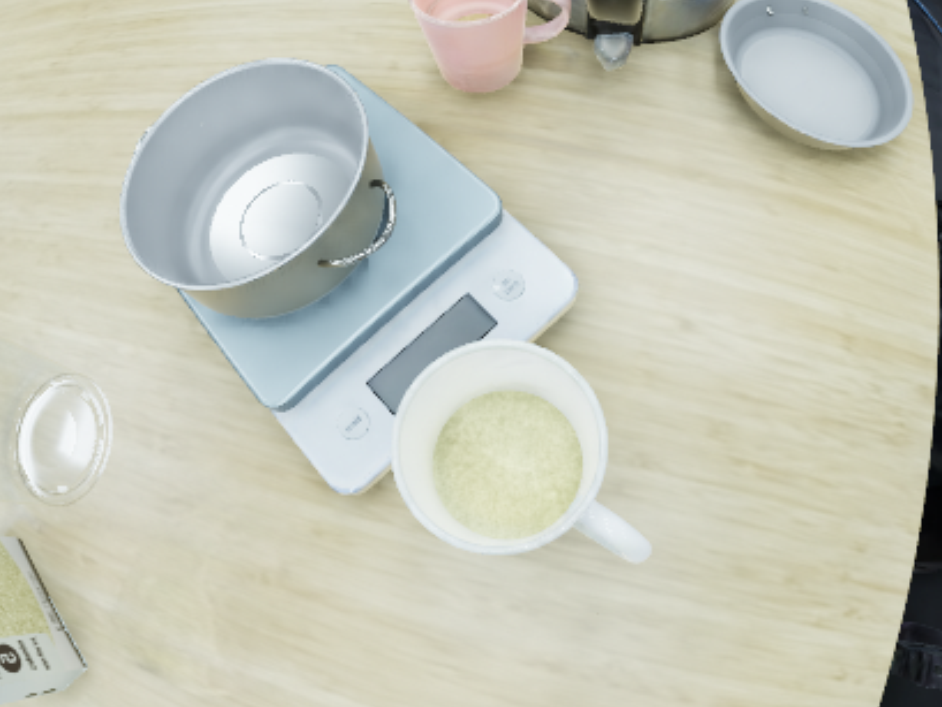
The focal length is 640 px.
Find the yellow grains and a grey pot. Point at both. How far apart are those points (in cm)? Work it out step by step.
Yellow grains: pixel (512, 493), depth ≈ 26.1 cm
Grey pot: pixel (219, 222), depth ≈ 31.2 cm
Difference in the image plane ≈ 19.6 cm
Depth difference = 31.2 - 26.1 = 5.1 cm
Straight-line distance = √(difference in the image plane² + depth difference²) = √(19.6² + 5.1²) = 20.3 cm
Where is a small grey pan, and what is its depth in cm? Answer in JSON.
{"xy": [768, 37], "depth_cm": 31.9}
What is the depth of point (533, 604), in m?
0.28
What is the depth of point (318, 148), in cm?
31.1
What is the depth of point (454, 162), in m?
0.30
